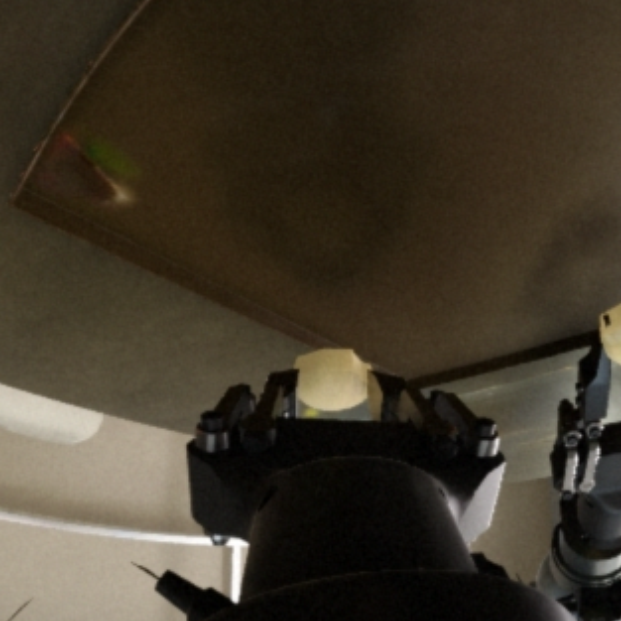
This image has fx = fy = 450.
From where the picture was taken, the cream rounded chunk @ <328, 389> is about 0.209 metres away.
The picture puts the spot at <272, 199> at a depth of 0.215 metres.
The scene depth at the spot at <417, 147> is 0.182 metres.
The spot at <124, 139> sits 0.177 metres from the camera.
Taking depth into account, the spot at <272, 199> and the cream rounded chunk @ <328, 389> are 0.096 metres apart.
The spot at <445, 78> lies at a distance from the spot at <124, 139> of about 0.135 metres.
The depth of the spot at <98, 530> is 1.173 metres.
